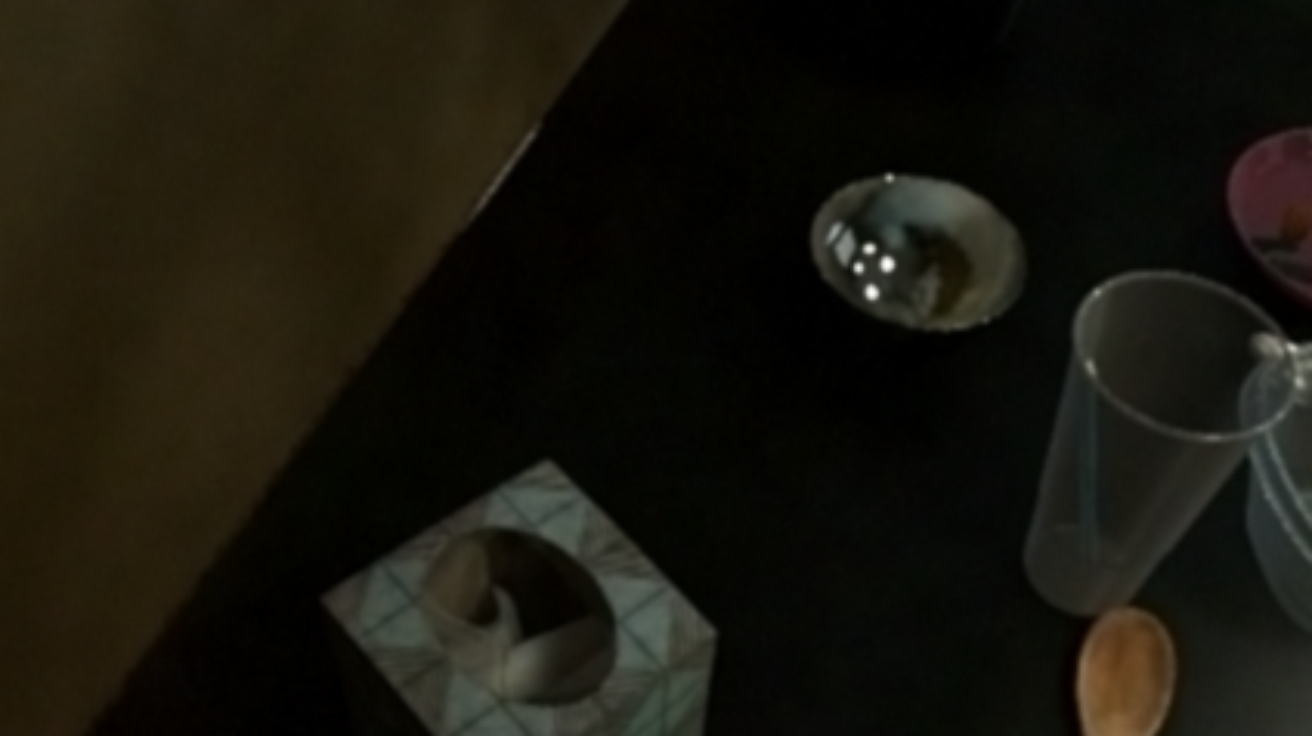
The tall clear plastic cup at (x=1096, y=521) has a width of 8.3 cm.
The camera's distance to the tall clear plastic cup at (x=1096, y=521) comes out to 67.4 cm.
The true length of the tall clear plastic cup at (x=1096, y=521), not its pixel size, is 16.8 cm.
